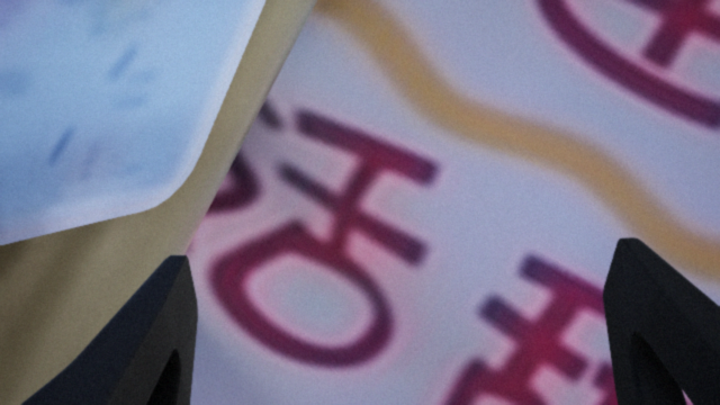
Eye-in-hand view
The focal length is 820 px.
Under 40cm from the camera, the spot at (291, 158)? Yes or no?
yes

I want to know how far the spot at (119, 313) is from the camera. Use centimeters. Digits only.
11.3

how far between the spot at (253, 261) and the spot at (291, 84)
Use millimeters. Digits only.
48

